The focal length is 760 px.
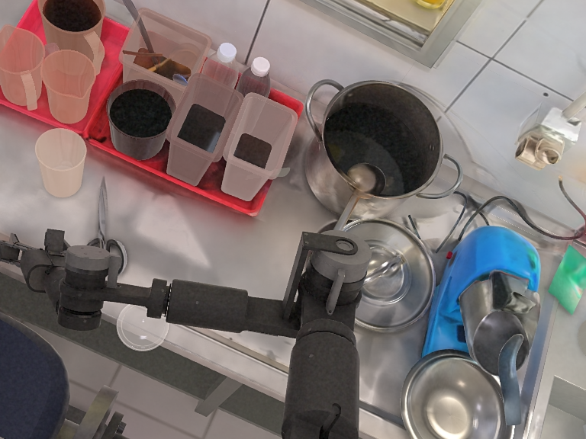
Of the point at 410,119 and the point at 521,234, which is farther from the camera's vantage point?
the point at 521,234

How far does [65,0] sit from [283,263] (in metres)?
0.635

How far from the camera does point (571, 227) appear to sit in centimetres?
165.9

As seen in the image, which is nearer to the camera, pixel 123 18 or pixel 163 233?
pixel 163 233

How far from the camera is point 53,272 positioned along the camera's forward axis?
1093 millimetres

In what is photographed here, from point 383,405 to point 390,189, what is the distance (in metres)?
0.410

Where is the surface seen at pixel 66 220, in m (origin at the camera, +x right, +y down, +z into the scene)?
(-0.416, 0.002, 1.382)

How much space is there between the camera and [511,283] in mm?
1339

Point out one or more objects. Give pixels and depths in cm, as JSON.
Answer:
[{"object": "blue ice shaving machine", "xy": [498, 306], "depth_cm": 130.4}, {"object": "steel ladle", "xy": [368, 182], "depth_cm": 136.2}, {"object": "translucent plastic container", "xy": [208, 122], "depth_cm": 142.5}, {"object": "steel pot", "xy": [354, 128], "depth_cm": 148.1}, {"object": "small measuring jug", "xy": [68, 81], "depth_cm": 144.1}]

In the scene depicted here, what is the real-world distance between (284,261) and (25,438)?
34.69 inches

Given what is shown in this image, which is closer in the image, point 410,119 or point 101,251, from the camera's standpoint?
point 101,251

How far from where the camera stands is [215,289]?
1.004 metres

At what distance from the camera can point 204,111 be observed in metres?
1.431

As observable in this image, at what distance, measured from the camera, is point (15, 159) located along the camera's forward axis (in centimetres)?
140.1

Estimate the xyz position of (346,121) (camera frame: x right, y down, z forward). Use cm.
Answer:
(10.6, -19.2, 148.1)

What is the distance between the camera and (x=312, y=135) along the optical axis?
1.591 meters

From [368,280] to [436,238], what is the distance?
8.03 inches

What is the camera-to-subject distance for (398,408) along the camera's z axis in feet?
4.632
